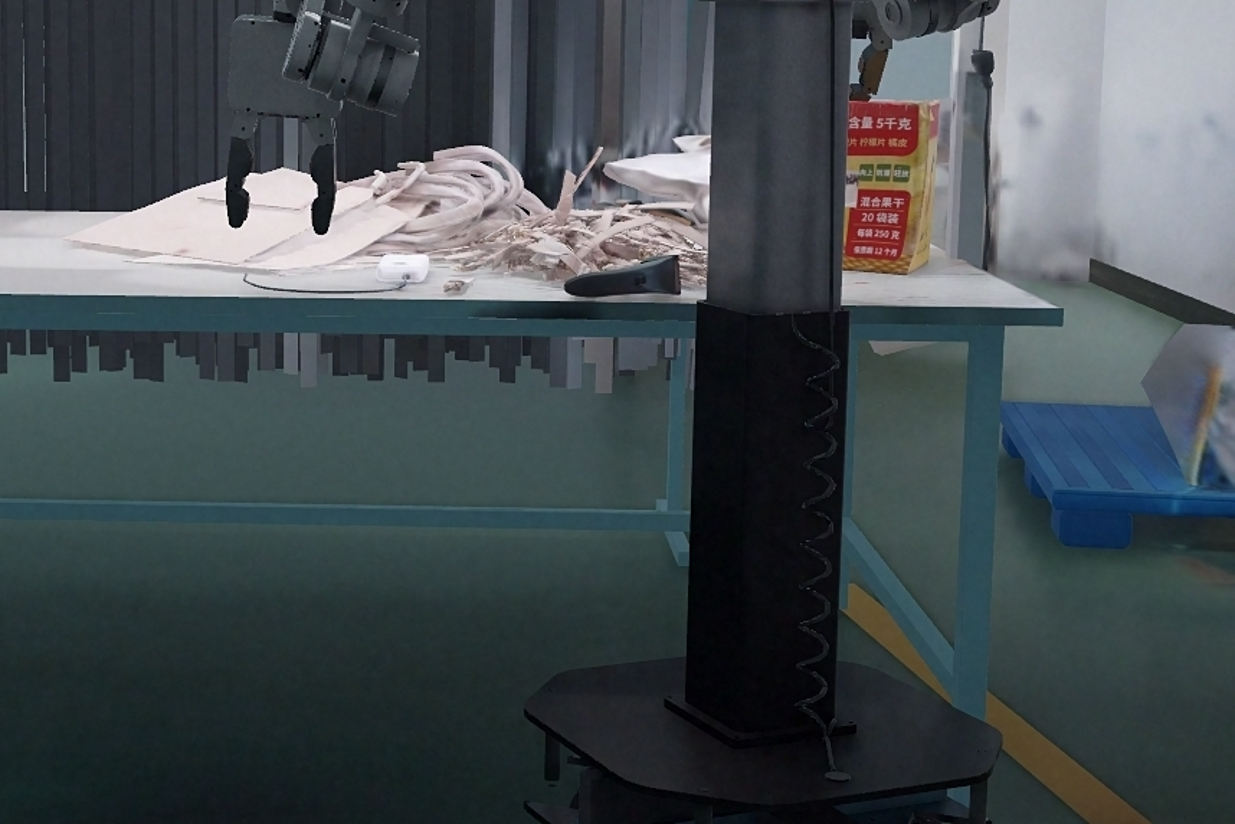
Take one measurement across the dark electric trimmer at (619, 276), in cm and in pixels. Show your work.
Physical size ≈ 16.2 cm
Opposite edges: (570, 278), (680, 274)
Apparent size = √((680 - 570)² + (278 - 274)²) = 110 px
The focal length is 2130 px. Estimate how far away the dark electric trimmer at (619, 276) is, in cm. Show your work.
Distance from the camera = focal length × physical size / apparent size = 2130 × 16.2 / 110 = 313.7 cm
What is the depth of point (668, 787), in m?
2.429
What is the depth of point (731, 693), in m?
2.584
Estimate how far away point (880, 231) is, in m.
3.276
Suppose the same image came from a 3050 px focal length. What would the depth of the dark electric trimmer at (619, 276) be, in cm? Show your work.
Distance from the camera = focal length × physical size / apparent size = 3050 × 16.2 / 110 = 449.2 cm
